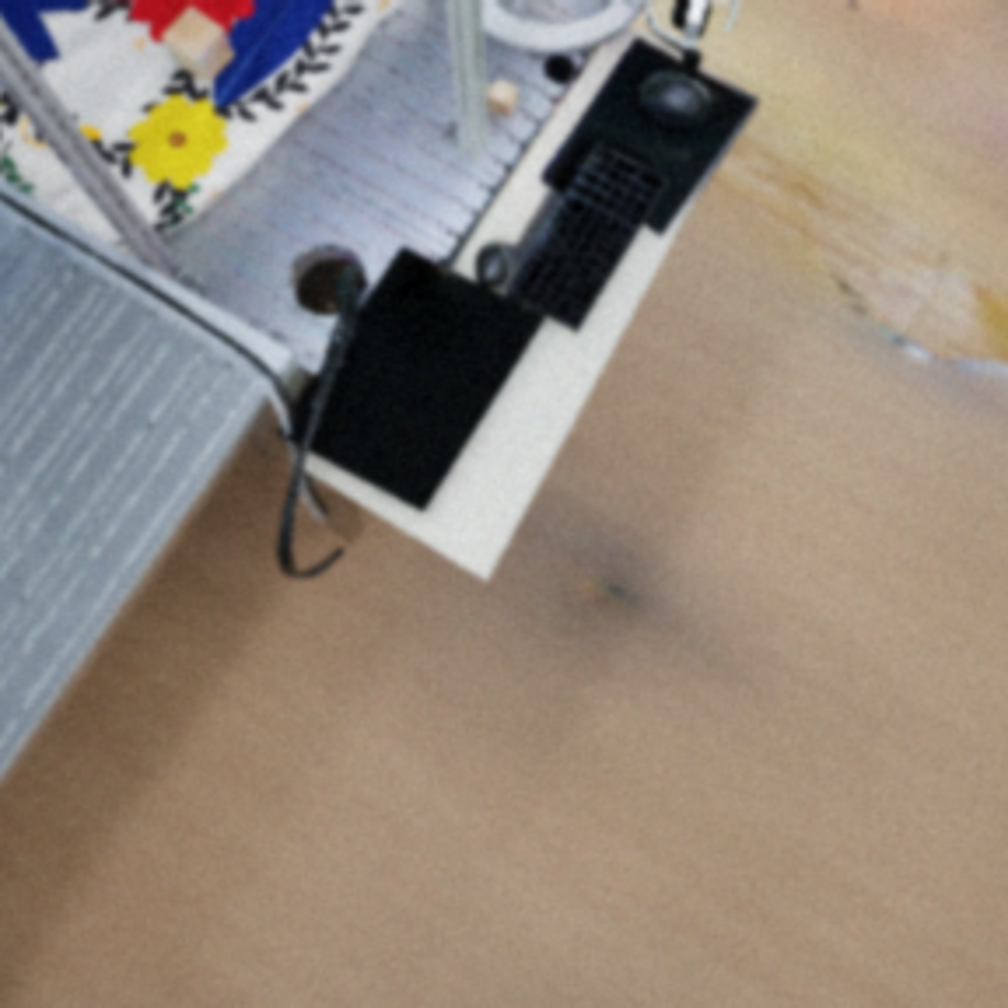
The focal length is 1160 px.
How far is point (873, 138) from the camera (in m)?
2.391
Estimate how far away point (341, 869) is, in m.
2.069
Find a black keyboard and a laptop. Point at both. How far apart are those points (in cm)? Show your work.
Black keyboard: at (551, 267), depth ≈ 150.4 cm
Laptop: at (470, 334), depth ≈ 148.2 cm
Difference across the image ≈ 13.6 cm
Depth difference = 150.4 − 148.2 = 2.2 cm
Total distance = √(difference across the image² + depth difference²) = √(13.6² + 2.2²) = 13.8 cm
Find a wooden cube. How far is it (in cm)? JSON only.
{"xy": [190, 47], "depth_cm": 154.2}
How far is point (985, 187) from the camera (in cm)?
236.0
